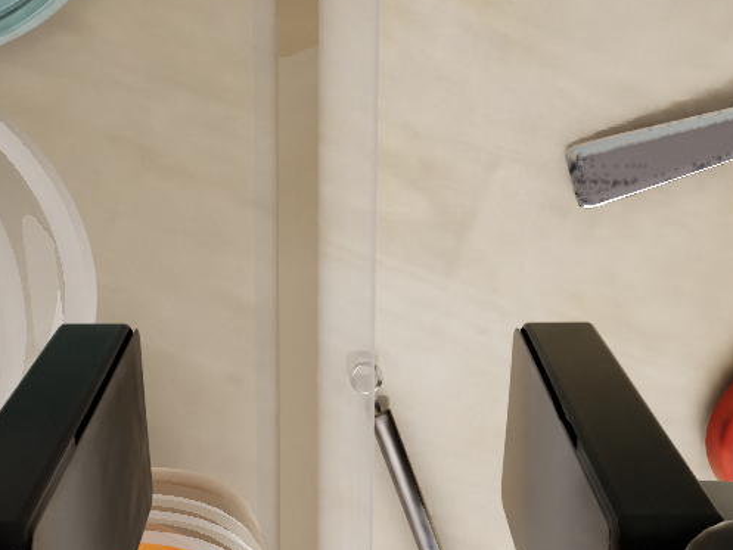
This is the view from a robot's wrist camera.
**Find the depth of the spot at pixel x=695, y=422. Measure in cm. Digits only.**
25.7

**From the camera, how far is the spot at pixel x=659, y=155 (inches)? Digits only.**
9.5

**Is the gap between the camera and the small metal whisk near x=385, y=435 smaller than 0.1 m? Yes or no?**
No

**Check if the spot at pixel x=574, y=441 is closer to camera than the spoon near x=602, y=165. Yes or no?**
Yes

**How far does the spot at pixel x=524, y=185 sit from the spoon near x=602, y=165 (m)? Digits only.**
0.020

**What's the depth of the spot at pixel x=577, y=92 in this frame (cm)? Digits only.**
24.3

